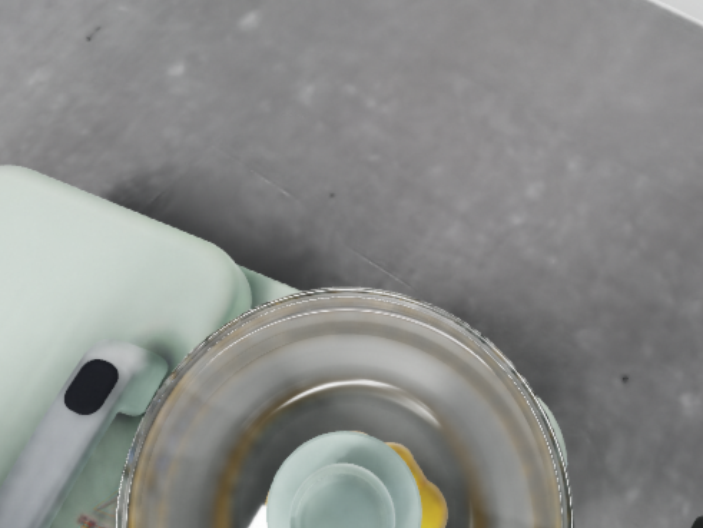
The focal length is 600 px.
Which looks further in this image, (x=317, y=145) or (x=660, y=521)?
(x=317, y=145)

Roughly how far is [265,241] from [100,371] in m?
0.175

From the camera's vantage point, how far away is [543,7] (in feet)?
1.552

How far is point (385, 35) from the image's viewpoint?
465 millimetres

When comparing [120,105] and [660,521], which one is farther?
[120,105]

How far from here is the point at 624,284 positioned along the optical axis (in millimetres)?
388

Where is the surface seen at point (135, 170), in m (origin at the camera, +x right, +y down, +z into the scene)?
(-0.152, -0.065, 0.423)

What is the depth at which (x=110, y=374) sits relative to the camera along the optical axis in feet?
0.799

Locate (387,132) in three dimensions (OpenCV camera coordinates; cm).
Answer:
(2.6, -9.5, 43.3)

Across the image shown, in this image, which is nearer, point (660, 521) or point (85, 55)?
point (660, 521)

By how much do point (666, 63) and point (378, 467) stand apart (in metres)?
0.412

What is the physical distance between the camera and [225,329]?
221mm

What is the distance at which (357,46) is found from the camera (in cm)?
46.1

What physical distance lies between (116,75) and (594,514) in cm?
44.1

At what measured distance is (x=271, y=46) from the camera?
18.17 inches

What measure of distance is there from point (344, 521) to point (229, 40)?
397 mm

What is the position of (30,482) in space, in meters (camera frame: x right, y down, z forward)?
(-0.122, 0.083, 0.227)

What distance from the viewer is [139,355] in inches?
9.92

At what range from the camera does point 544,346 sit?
374 mm

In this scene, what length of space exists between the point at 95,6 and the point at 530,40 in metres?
0.341

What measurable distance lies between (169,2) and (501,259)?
1.076 feet

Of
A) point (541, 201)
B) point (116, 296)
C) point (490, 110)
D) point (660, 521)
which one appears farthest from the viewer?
point (490, 110)

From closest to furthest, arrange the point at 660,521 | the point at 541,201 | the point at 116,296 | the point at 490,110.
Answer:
the point at 116,296 → the point at 660,521 → the point at 541,201 → the point at 490,110
